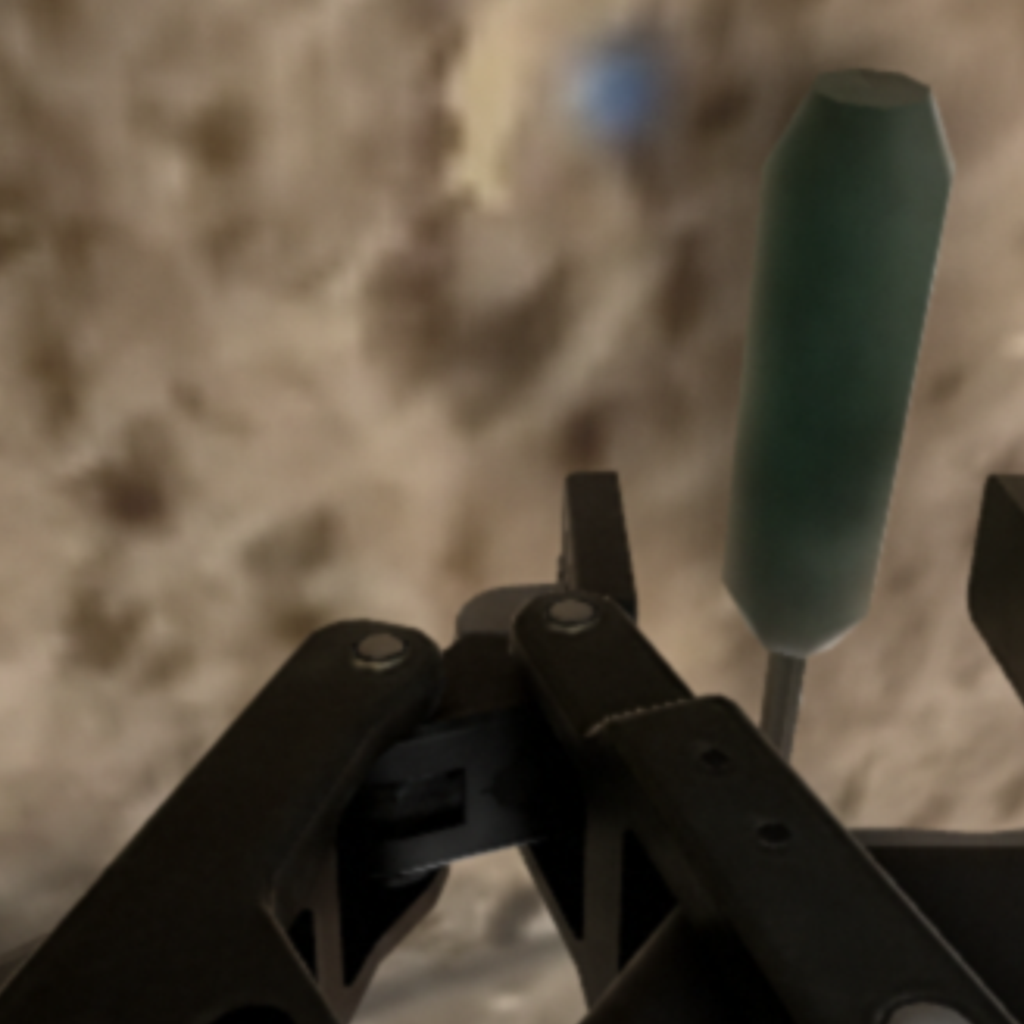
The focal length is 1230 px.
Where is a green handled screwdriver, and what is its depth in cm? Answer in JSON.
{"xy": [841, 185], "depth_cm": 15.3}
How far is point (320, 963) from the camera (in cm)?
9.7
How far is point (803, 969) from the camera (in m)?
0.072
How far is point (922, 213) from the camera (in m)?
0.155
